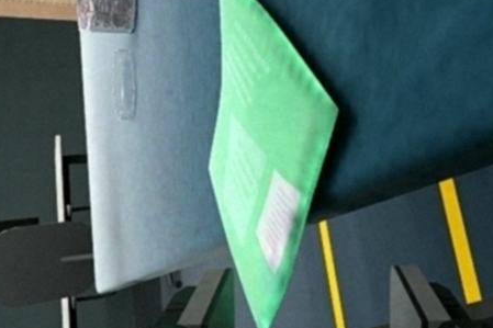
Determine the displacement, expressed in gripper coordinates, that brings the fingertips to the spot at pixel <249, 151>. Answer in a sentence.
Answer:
It's 0.020 meters to the left, 0.037 meters up and 0.038 meters forward in the gripper's frame.
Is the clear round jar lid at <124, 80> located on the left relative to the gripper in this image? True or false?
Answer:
true
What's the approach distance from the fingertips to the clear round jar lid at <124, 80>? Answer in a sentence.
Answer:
I'd say 0.301 meters.
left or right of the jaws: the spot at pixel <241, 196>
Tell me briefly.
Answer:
Left, judging by the image.
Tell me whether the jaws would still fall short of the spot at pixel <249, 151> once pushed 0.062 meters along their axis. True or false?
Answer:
false
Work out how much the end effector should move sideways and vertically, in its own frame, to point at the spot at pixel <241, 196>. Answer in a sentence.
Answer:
The sideways and vertical offset from the gripper's axis to the spot at pixel <241, 196> is 0.025 meters to the left and 0.020 meters up.
